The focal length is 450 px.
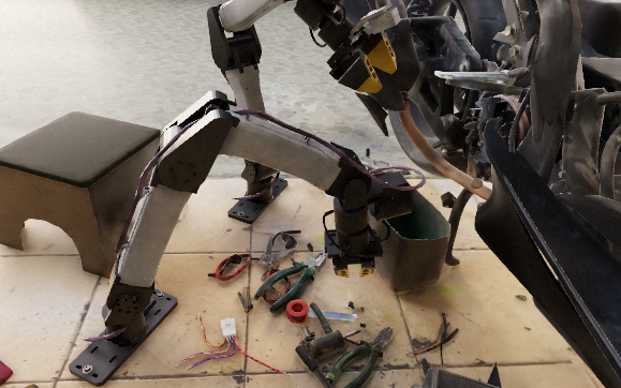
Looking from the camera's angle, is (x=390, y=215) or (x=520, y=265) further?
(x=390, y=215)

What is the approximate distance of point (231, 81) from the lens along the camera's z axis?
1.01 meters

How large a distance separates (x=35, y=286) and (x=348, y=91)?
152.0 cm

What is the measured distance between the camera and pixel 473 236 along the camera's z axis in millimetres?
1084

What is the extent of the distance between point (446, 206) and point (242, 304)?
0.47 meters

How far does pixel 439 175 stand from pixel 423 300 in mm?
367

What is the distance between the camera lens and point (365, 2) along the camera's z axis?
93.0 centimetres

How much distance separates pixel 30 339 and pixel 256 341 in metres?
0.39

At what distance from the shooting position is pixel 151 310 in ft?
2.75

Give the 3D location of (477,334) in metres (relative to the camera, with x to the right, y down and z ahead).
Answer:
(0.311, 0.262, 0.844)

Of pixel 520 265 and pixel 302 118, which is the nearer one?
pixel 520 265

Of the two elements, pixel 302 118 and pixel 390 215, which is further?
pixel 302 118

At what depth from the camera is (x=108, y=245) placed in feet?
2.92

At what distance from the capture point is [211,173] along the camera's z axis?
1277mm

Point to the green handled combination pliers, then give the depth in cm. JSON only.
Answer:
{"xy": [313, 262], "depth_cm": 95.7}

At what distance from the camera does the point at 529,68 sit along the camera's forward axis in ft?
1.91

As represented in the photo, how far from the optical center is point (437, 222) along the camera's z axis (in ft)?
3.03

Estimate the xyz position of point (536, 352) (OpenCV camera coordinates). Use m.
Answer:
(0.409, 0.286, 0.820)
